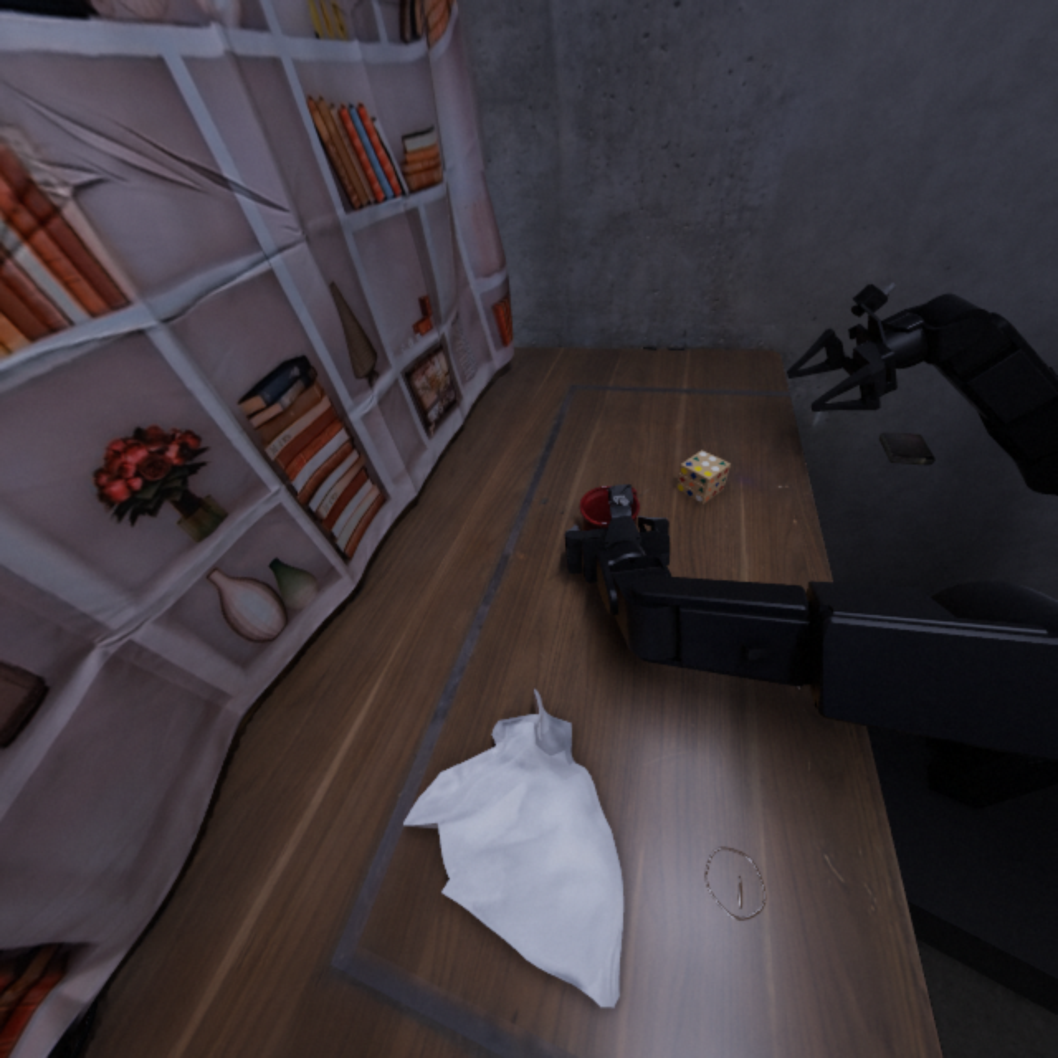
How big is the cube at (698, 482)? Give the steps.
True span ≈ 8.2 cm
Edge pixels: (691, 498), (713, 454)
Apparent span = √((713 - 691)² + (498 - 454)²) = 49 px
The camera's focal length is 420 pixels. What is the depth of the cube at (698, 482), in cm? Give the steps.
Distance from the camera = focal length × true span / apparent span = 420 × 8.2 / 49 = 70.3 cm
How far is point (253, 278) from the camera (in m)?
0.45
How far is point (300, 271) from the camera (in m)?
0.49
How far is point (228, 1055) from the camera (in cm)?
33.7
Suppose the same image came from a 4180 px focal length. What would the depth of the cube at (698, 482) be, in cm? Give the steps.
Distance from the camera = focal length × true span / apparent span = 4180 × 8.2 / 49 = 699.5 cm
